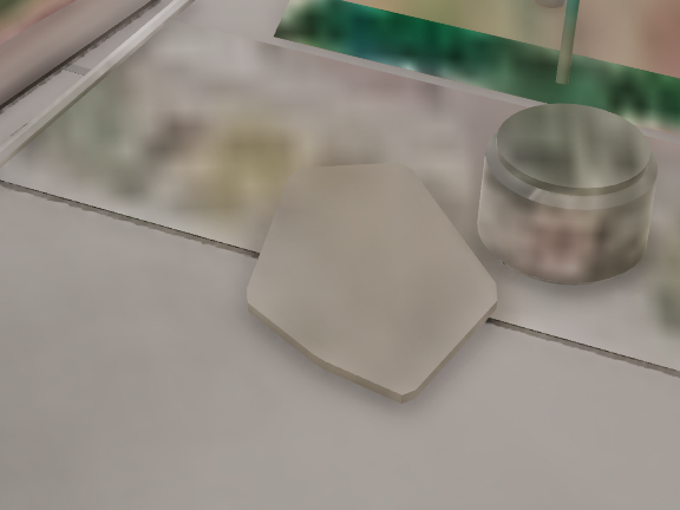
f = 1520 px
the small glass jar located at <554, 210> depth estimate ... 471mm.
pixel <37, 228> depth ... 512mm.
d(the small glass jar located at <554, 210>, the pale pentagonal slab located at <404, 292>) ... 53mm.
